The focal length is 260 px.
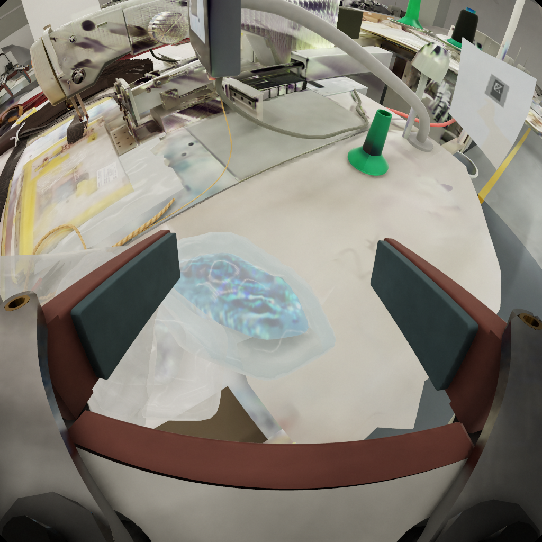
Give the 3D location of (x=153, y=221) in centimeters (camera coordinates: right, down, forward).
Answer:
(-15.0, -6.3, 30.4)

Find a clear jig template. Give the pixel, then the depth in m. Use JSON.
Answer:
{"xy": [90, 177], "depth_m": 0.344}

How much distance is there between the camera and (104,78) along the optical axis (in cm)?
54.9

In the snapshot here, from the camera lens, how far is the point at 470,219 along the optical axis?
1.063 ft

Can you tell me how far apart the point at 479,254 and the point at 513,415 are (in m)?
0.382

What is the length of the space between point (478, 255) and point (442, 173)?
183mm

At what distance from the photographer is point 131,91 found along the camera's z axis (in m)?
0.303

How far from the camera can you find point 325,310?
0.262 m

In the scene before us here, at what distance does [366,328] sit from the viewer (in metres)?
0.243

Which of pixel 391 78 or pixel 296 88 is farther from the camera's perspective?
pixel 296 88

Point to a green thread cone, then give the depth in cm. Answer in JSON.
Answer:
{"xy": [378, 166], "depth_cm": 35.2}

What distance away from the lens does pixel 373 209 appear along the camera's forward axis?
328mm

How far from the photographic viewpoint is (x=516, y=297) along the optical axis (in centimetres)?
113.1

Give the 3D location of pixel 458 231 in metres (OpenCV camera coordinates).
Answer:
(0.276, -0.059, 0.313)

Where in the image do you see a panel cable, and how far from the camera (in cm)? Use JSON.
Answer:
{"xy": [219, 81], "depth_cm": 19.9}

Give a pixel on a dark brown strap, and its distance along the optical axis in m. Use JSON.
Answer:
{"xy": [75, 128], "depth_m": 0.428}

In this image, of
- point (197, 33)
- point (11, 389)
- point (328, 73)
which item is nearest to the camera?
point (11, 389)

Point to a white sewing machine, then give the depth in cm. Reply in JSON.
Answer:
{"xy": [116, 31], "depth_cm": 26.2}

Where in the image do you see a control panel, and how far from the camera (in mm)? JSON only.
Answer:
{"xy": [208, 40], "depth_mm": 147}

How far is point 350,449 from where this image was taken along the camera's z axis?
2.1 centimetres

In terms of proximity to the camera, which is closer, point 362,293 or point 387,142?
point 362,293

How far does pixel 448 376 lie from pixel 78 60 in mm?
592
